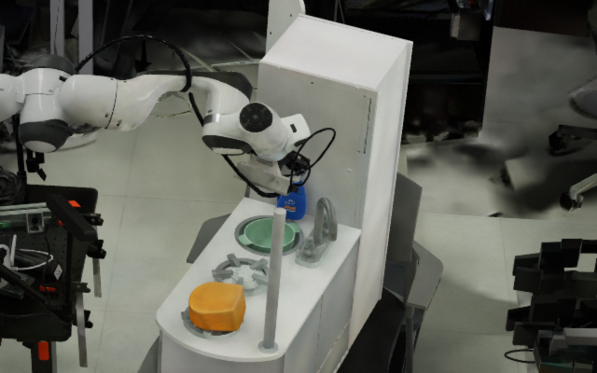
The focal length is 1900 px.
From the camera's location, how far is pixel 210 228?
15.947 ft

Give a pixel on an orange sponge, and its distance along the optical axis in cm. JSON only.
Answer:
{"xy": [229, 302], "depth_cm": 408.4}

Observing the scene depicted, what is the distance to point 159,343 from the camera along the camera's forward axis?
4.23 m

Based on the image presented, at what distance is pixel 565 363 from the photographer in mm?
4314

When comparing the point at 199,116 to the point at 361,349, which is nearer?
the point at 199,116

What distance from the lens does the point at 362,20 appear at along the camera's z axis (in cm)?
555.0

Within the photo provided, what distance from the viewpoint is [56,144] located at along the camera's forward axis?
4.11 m

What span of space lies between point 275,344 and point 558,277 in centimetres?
93.9

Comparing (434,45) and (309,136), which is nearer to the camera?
(309,136)

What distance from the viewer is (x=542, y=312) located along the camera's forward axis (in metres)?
4.54

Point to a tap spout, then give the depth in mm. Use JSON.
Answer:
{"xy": [319, 214], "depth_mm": 4348}

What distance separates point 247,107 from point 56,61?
0.43 metres

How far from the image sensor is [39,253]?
4.54m

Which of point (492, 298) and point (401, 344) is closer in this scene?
point (401, 344)

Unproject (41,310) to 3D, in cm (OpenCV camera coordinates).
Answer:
(-59.2, 28.7, 437.6)

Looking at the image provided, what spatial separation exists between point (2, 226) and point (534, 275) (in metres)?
1.31

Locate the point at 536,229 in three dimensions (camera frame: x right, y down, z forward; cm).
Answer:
(76.3, 13.9, 608.3)

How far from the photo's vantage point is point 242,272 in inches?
168.76

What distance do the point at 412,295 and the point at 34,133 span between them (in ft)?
3.58
